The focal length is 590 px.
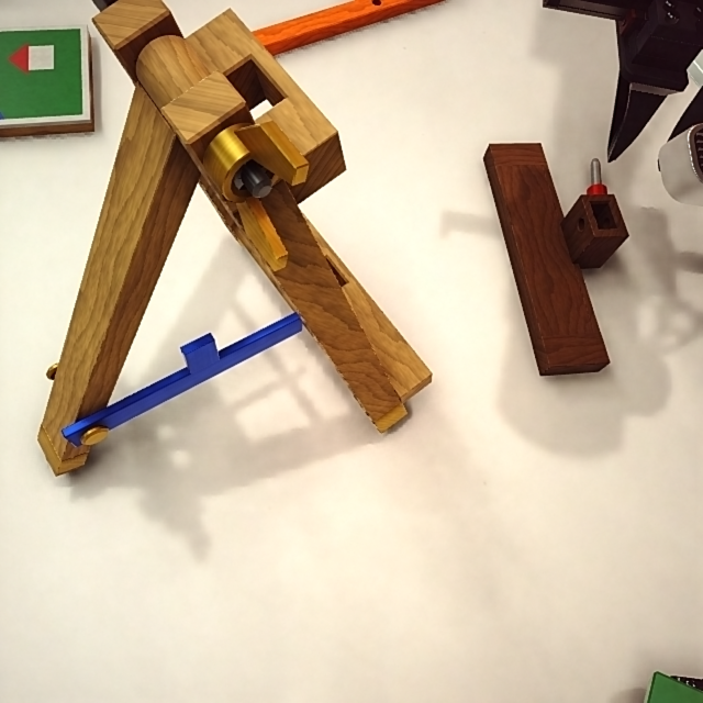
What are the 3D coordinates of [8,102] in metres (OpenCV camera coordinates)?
(-0.198, -0.143, 0.340)

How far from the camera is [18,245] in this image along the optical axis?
315 millimetres

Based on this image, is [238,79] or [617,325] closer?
[238,79]

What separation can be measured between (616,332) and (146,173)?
276 millimetres

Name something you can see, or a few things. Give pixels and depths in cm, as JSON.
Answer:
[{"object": "wooden leg", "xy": [154, 188], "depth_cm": 15.1}, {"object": "nut", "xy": [233, 148], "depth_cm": 12.7}, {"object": "blue bar", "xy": [199, 358], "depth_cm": 23.4}, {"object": "dark brown wooden beam", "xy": [553, 260], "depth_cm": 33.3}]

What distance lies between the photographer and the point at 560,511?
0.289 metres

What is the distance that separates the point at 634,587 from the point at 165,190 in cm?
26.8

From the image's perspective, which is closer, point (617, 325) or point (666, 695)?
point (666, 695)

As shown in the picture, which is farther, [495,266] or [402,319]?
[495,266]

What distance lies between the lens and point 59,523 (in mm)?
261

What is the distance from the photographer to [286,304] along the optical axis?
12.53 inches

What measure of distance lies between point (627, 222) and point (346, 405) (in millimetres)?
217

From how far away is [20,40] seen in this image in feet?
1.182

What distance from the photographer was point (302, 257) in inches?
6.83

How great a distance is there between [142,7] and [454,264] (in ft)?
0.764

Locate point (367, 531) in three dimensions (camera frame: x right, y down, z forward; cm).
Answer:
(0.7, 8.4, 27.4)

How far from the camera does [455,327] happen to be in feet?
1.063

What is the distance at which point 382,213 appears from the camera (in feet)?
1.149
